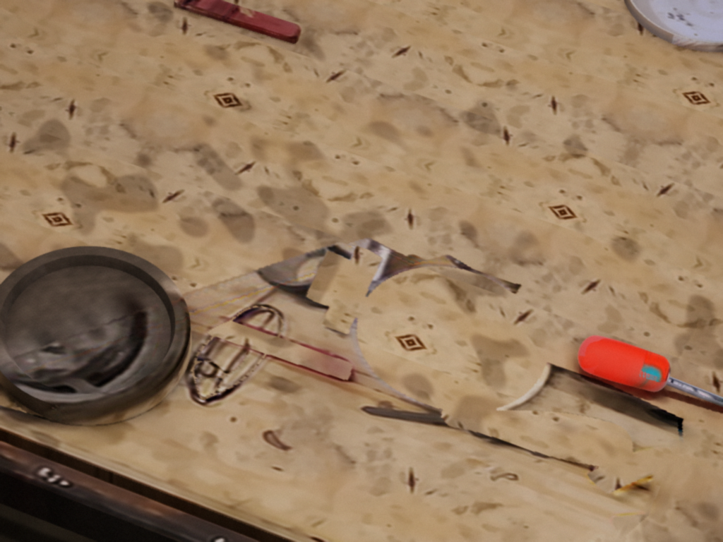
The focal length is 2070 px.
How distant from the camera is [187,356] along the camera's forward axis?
46.74 inches

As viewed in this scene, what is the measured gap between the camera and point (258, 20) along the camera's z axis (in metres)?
1.391

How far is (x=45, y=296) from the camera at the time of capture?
1.203 meters

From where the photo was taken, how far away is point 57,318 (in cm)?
119.3

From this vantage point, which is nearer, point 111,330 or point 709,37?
point 111,330

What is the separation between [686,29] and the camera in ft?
4.695

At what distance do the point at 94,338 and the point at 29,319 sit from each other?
40mm

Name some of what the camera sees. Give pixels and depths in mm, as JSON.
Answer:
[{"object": "orange handled screwdriver", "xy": [618, 360], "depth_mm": 1200}, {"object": "red flat bar", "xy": [244, 21], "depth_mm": 1389}]

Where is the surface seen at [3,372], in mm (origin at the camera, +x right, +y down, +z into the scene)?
(-201, 57, 1157)

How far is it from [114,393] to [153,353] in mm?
41

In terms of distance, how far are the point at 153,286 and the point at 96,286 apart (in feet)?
0.110

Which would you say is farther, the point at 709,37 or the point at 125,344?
the point at 709,37

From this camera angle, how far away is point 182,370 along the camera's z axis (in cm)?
118.3

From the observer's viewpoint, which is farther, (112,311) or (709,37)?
(709,37)

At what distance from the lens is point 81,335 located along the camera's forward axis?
118.6 centimetres

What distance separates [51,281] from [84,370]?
0.070 meters

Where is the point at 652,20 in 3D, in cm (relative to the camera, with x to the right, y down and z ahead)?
(20.2, -17.4, 143.4)

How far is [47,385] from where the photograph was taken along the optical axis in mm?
1160
